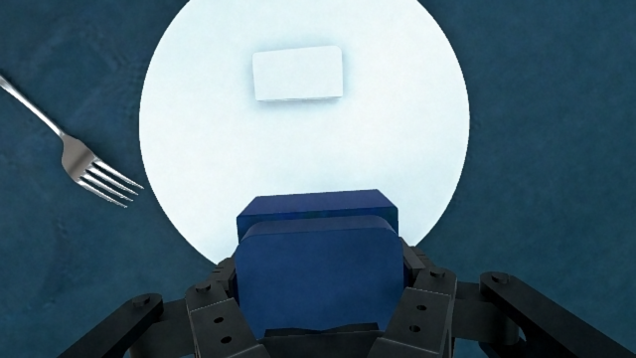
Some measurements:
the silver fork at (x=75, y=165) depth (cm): 19.9
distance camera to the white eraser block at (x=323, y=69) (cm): 18.9
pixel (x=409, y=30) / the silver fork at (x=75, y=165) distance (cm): 23.1
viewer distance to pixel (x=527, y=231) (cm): 22.1
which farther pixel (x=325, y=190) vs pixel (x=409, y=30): pixel (x=325, y=190)
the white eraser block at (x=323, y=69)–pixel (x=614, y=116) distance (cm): 20.1
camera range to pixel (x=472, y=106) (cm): 20.7
